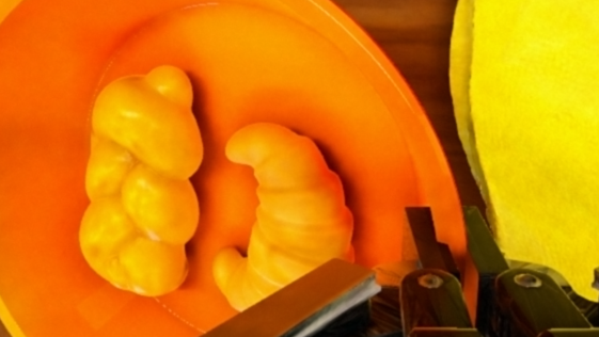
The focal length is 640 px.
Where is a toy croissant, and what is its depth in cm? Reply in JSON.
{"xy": [301, 187], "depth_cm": 18.0}
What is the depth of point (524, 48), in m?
0.200
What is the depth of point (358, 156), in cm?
19.1
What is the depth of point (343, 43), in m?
0.139
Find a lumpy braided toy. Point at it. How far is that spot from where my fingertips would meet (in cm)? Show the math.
Where the fingertips would meet: at (437, 241), depth ≈ 17.0 cm
Lumpy braided toy: at (146, 151), depth ≈ 19.0 cm
Ahead = object depth − fingertip depth = 19.0 − 17.0 = 2.0 cm
Right of the fingertips ≈ -8.2 cm
Down from the fingertips ≈ -2.4 cm
Straight-line distance = √(ahead² + right² + down²) = √(2.0² + (-8.2)² + (-2.4)²) = 8.8 cm
